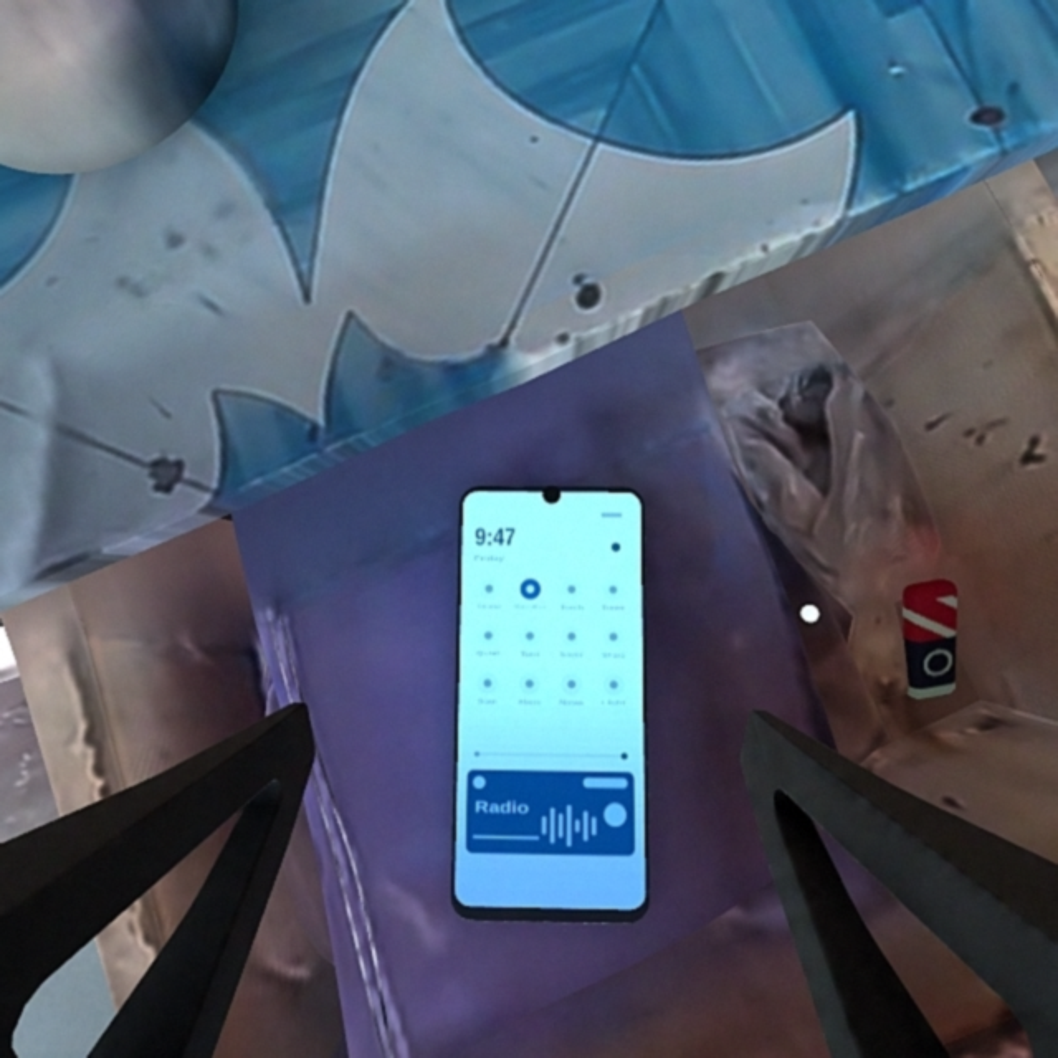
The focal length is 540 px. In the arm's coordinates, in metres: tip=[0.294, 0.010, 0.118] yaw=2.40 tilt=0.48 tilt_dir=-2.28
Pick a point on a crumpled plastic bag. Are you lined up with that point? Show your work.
Crumpled plastic bag: pixel (862, 543)
Spot straight below the gripper: (533, 664)
Error right in the picture ≈ 0.151 m
Error up in the picture ≈ 0.050 m
Picture right, in the arm's axes = (cos(yaw), sin(yaw)) = (cos(2.40), sin(2.40)) = (-0.737, 0.675)
Picture up, in the arm's axes = (-sin(yaw), cos(yaw)) = (-0.675, -0.737)
Move = error right × picture right + error up × picture up = 0.151 × (-0.737, 0.675) + 0.050 × (-0.675, -0.737) = (-0.145, 0.065) m
Goal = tip + move = (0.294, 0.010) + (-0.145, 0.065) = (0.149, 0.075) m
Distance to move = √((-0.145)² + 0.065²) = 0.159 m
Lined up (within 0.02 m)? 0.159 ≥ 0.02, so no
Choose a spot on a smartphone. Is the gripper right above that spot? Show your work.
Smartphone: pixel (521, 832)
Spot straight below the gripper: (533, 664)
Error right in the picture ≈ -0.003 m
Error up in the picture ≈ -0.060 m
Picture right, in the arm's axes = (cos(yaw), sin(yaw)) = (cos(2.40), sin(2.40)) = (-0.737, 0.675)
Picture up, in the arm's axes = (-sin(yaw), cos(yaw)) = (-0.675, -0.737)
Move = error right × picture right + error up × picture up = -0.003 × (-0.737, 0.675) + (-0.060) × (-0.675, -0.737) = (0.043, 0.042) m
Goal = tip + move = (0.294, 0.010) + (0.043, 0.042) = (0.337, 0.052) m
Distance to move = √(0.043² + 0.042²) = 0.060 m
Lined up (within 0.02 m)? 0.060 ≥ 0.02, so no
